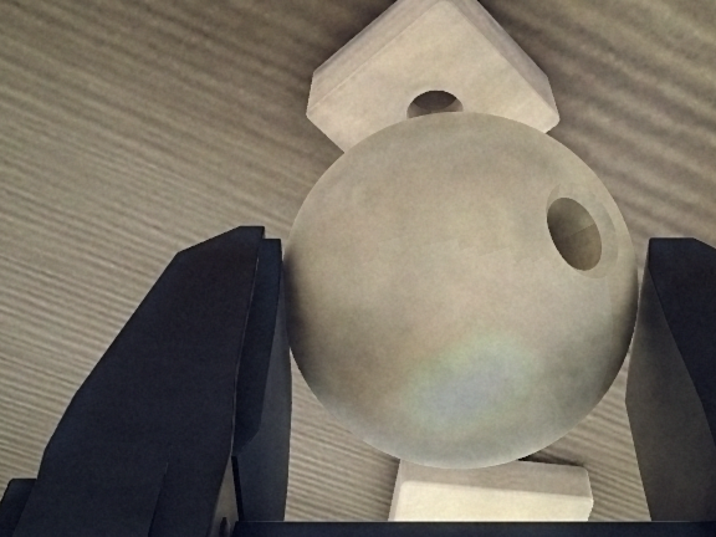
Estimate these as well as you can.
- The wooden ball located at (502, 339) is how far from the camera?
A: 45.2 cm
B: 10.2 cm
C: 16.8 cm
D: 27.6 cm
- B
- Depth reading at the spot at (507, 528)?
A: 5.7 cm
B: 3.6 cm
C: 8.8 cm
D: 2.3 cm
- C
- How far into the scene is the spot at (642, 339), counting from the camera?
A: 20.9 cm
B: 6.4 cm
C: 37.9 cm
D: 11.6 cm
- D
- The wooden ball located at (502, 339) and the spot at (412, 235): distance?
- 1.4 cm
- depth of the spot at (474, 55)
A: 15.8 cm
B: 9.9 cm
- A
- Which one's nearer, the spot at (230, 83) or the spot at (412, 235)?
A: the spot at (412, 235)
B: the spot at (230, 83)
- A
